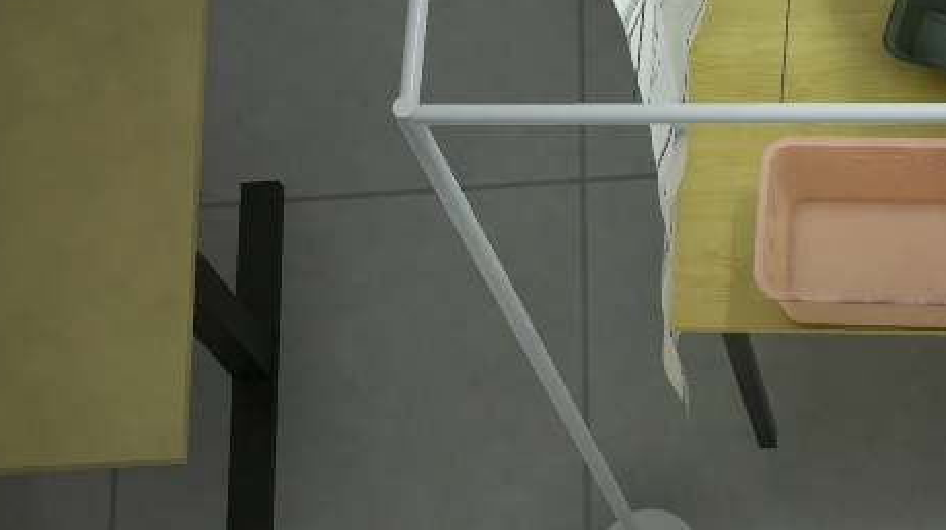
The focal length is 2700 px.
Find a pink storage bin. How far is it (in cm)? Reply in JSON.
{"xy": [854, 235], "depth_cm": 368.2}
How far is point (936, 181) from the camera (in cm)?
362.0
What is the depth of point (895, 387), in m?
4.38
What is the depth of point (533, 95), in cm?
467.5
